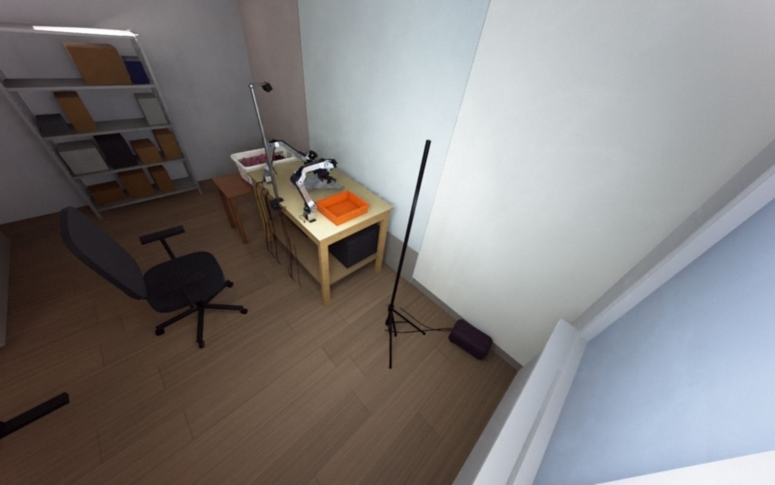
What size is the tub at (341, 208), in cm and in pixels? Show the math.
True size ~ 36.2 cm
Edges: (322, 215), (363, 200)
Size in pixels = sqrt((363 - 322)**2 + (215 - 200)**2) = 44 px
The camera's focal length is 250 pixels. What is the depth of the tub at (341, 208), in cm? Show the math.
Depth = focal length * true size / size in pixels = 250 * 36.2 / 44 = 205.7 cm
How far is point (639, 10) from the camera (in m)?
0.966
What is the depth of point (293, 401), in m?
1.768
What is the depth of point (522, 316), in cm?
188.3
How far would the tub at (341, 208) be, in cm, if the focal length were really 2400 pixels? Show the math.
Depth = focal length * true size / size in pixels = 2400 * 36.2 / 44 = 1974.5 cm
